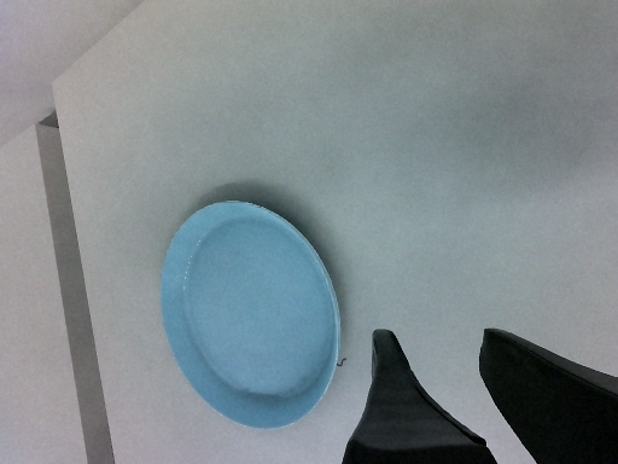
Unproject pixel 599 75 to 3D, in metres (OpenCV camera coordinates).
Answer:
(0.142, -0.076, 0.147)

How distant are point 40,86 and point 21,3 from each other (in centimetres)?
15.4

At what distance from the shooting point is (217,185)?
27.2 centimetres

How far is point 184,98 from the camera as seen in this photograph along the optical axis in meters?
0.284

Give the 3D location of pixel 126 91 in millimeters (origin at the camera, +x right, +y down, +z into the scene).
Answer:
(-197, -152, 325)

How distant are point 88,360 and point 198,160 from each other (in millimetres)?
372

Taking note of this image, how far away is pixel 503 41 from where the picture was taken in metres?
0.165

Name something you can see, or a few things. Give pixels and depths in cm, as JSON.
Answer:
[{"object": "blue plate", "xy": [226, 308], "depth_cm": 27.3}]

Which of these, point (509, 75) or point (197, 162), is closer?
point (509, 75)

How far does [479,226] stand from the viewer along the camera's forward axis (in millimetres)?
176

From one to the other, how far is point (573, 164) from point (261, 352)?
0.807 ft

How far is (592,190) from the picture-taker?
15.2cm

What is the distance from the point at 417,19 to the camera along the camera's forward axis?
0.605 ft

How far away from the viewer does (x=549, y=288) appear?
163 mm

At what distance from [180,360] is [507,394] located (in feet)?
0.886

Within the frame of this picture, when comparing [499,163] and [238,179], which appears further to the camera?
[238,179]

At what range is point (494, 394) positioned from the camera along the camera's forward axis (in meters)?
0.104

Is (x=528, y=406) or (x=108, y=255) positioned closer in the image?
(x=528, y=406)
